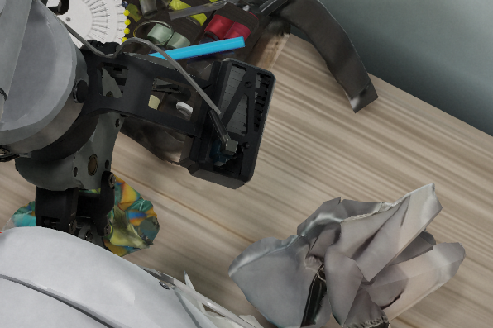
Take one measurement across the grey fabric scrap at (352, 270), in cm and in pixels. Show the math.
Actual size ≈ 12.1 cm
Edge pixels: (267, 320), (425, 228)
Apparent size = sqrt((425 - 267)^2 + (320 - 228)^2) = 183 px
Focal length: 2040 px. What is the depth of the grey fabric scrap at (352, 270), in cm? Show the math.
Distance = focal length * actual size / apparent size = 2040 * 12.1 / 183 = 134.9 cm
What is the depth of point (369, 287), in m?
1.327
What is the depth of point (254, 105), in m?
1.151
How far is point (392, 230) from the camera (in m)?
1.324
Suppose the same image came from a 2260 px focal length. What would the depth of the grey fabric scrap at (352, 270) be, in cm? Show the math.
Distance = focal length * actual size / apparent size = 2260 * 12.1 / 183 = 149.4 cm
